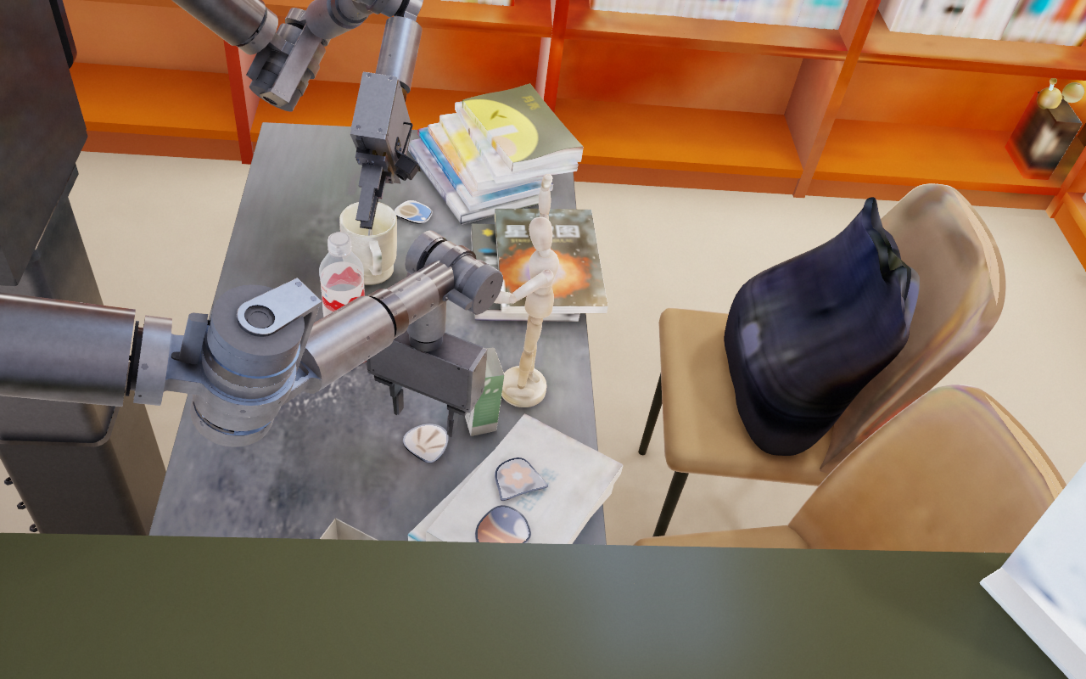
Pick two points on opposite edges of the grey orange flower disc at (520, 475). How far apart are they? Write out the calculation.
Real size ≈ 5.5 cm
Endpoints: (496, 483), (536, 470)
Size in the image = √((536 - 496)² + (483 - 470)²) = 42 px
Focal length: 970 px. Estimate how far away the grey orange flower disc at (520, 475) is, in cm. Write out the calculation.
Distance = focal length · real size / size in the image = 970 · 5.5 / 42 = 127.0 cm
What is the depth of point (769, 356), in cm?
170.6
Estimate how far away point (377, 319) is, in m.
0.977
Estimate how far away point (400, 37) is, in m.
1.245
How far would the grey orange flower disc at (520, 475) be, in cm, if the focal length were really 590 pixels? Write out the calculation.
Distance = focal length · real size / size in the image = 590 · 5.5 / 42 = 77.3 cm
